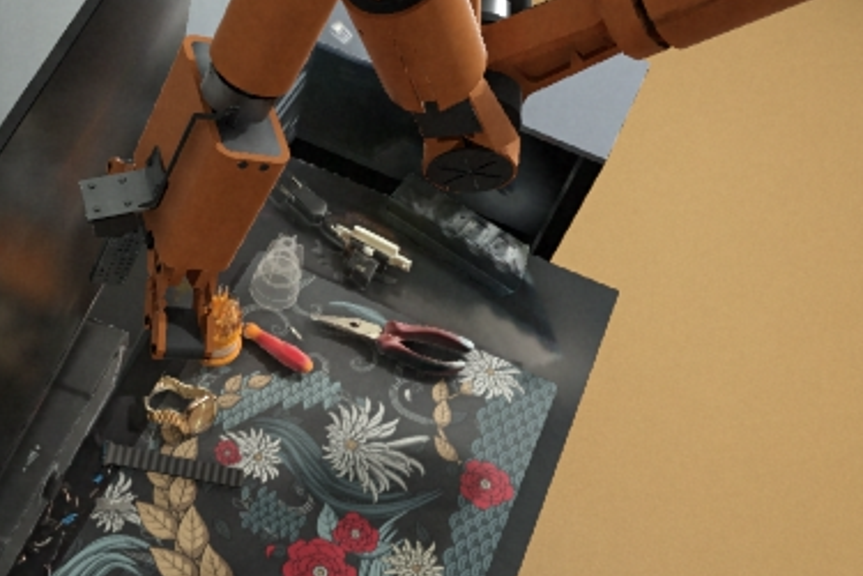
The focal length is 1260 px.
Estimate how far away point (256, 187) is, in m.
0.60
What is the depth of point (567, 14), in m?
0.74
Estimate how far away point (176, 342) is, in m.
0.65
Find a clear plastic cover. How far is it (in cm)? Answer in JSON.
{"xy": [270, 275], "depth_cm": 126.5}
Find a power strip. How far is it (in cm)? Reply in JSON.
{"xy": [445, 217], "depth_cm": 139.0}
